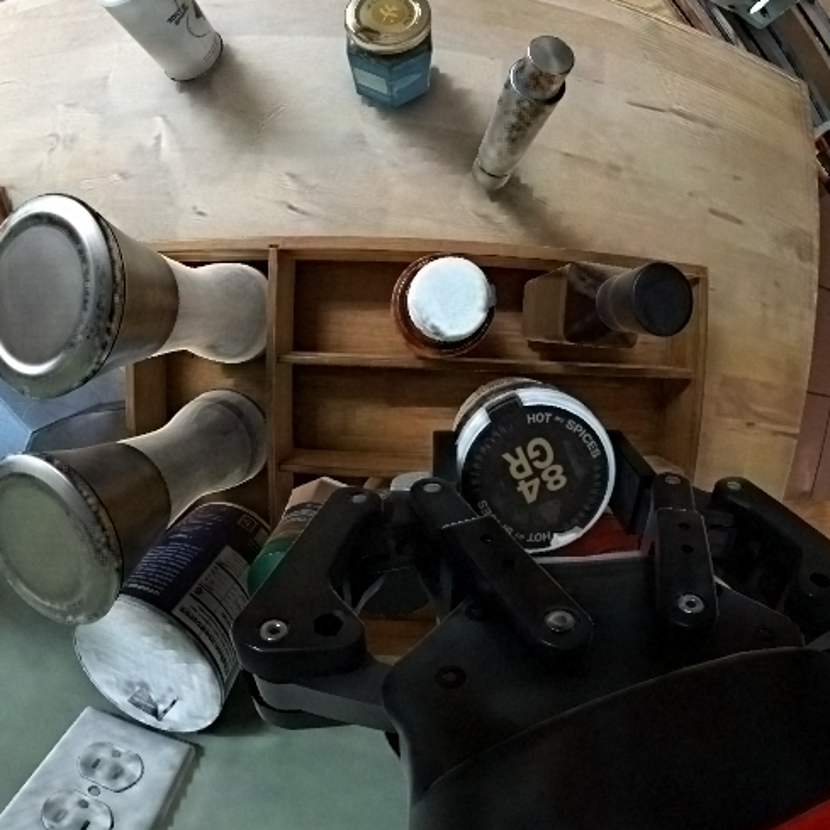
What horizontal-and-vertical displacement aligns the gripper with the white shaker bottle at x=180, y=24?
7.8 inches left / 8.8 inches up
To get the tool pointing straight at the tall salt shaker at x=226, y=294, which way do I go and by how much?
5.5 inches left / 1.8 inches up
Give the straight-line distance between the tall pepper grinder at x=213, y=460 and the tool tip.
6.3 inches
To grab the dark bottle at x=574, y=316, do I steer left or right?
right
